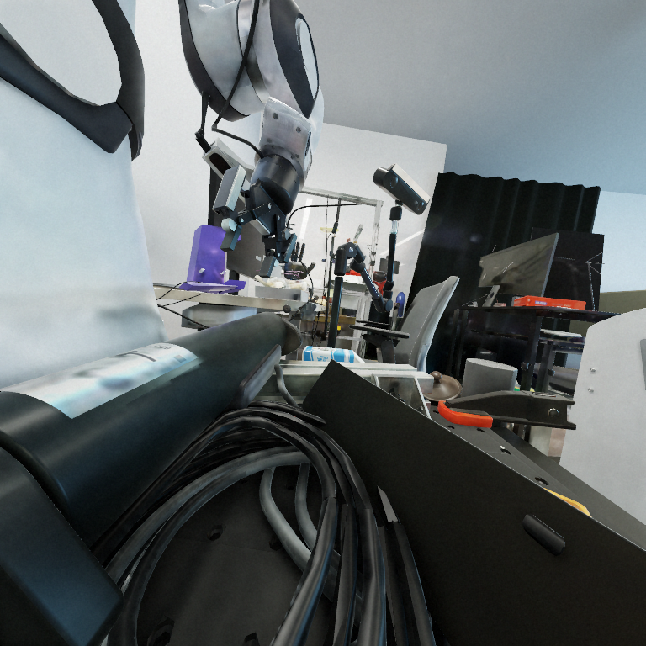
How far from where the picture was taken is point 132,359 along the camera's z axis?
61 millimetres

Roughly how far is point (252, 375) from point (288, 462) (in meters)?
0.05

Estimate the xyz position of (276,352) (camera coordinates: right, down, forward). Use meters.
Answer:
(-0.035, 0.022, 0.148)

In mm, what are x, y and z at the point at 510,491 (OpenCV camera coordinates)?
(44, 40, 46)

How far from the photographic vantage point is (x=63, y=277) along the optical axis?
6.2 cm

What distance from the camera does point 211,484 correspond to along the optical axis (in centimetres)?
8.4

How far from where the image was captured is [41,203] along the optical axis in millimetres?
59

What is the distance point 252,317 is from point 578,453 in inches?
21.60

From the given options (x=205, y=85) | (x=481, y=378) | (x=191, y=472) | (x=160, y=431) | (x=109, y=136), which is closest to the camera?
(x=160, y=431)

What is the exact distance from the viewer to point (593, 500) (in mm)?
127

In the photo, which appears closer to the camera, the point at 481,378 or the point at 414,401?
the point at 414,401

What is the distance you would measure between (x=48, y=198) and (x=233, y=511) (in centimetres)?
13.4

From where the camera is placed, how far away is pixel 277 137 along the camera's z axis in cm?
28.2

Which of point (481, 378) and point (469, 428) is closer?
point (469, 428)

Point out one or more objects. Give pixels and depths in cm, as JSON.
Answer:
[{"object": "black orange clamp", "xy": [532, 406], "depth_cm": 17.6}, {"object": "coiled black cable", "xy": [384, 609], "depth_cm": 3.7}]

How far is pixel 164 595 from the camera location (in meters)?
0.06

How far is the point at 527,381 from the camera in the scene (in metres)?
1.11
